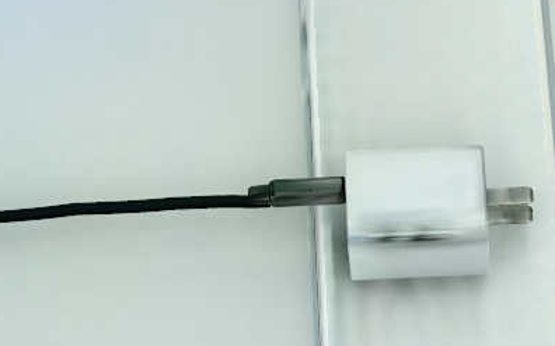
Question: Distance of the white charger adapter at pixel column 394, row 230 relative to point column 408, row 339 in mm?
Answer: Around 41 millimetres

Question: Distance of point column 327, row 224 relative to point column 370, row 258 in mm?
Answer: Around 34 millimetres

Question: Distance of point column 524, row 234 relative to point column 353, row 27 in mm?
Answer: Around 102 millimetres

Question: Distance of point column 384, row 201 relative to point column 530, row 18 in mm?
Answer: Around 110 millimetres

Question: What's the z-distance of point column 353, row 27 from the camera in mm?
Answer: Around 1003 millimetres

